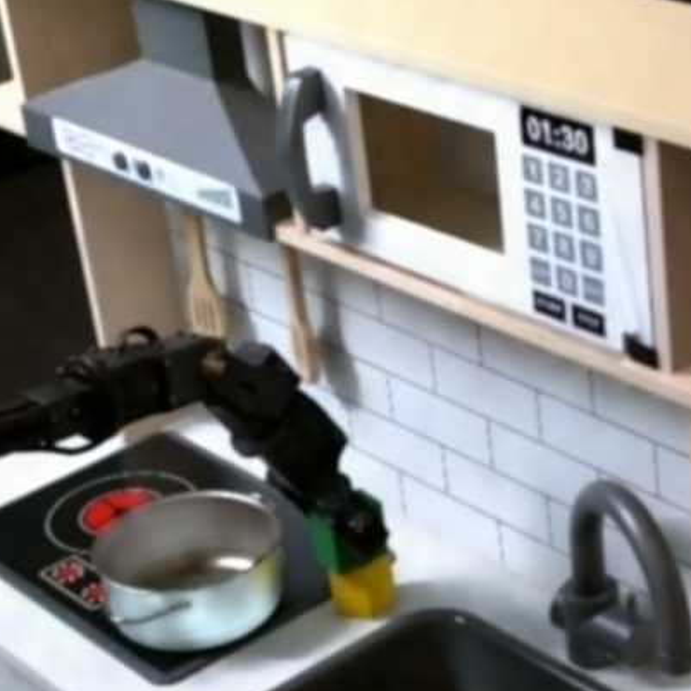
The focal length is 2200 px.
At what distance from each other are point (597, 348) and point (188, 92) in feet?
1.235

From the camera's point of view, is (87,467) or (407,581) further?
(87,467)

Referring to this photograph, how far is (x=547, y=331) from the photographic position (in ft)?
3.660

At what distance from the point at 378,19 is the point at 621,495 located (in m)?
0.288

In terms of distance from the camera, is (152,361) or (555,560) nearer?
(152,361)

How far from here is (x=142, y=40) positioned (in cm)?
138.9

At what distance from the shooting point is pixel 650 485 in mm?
1256

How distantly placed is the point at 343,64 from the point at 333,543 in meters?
0.318

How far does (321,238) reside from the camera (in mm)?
1255

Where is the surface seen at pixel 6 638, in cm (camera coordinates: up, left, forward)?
(-18.8, 21.8, 141.1)

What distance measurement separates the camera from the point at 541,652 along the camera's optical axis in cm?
131.3

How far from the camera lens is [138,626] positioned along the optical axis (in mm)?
1358

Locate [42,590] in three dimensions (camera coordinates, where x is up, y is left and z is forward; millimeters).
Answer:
(-162, 200, 1450)

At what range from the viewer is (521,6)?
3.782 feet

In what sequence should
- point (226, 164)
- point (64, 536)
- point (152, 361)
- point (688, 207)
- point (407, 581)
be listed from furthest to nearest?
1. point (64, 536)
2. point (407, 581)
3. point (226, 164)
4. point (152, 361)
5. point (688, 207)

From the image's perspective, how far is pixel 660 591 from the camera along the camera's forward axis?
1.169 metres

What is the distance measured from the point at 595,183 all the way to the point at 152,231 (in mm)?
595

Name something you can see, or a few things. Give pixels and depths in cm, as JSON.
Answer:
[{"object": "wooden spoon", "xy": [311, 362], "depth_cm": 145.6}, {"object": "faucet", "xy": [641, 529], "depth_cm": 117.9}, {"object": "wooden slotted spatula", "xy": [202, 309], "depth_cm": 155.3}, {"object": "pot", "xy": [190, 576], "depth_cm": 144.0}]
